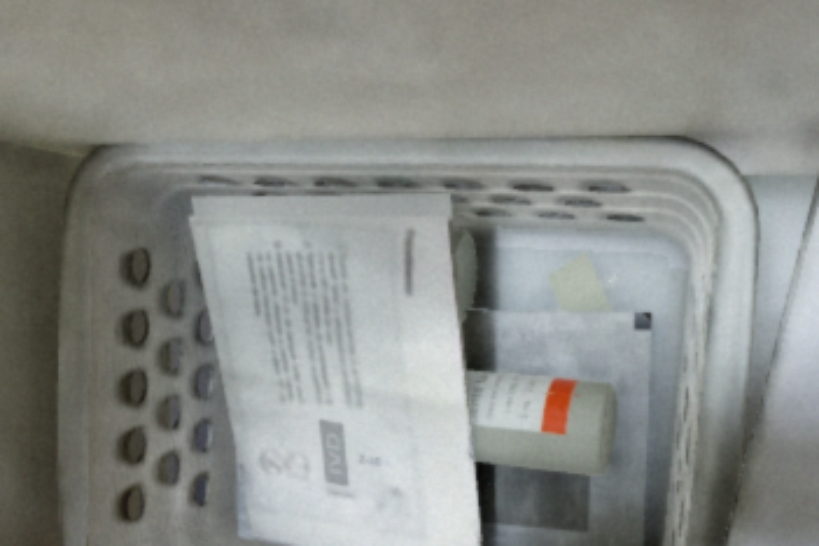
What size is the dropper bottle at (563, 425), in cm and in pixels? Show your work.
Real size ≈ 3.7 cm
Edge pixels: (471, 417), (615, 430)
Size in the image = √((615 − 471)² + (430 − 417)²) = 145 px
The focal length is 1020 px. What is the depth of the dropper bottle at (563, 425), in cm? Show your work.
Depth = focal length × real size ÷ size in the image = 1020 × 3.7 ÷ 145 = 26.0 cm
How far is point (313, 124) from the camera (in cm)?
20.5
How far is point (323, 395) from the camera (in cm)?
27.2
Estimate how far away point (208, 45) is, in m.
0.14
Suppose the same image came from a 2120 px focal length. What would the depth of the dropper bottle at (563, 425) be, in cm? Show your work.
Depth = focal length × real size ÷ size in the image = 2120 × 3.7 ÷ 145 = 54.1 cm
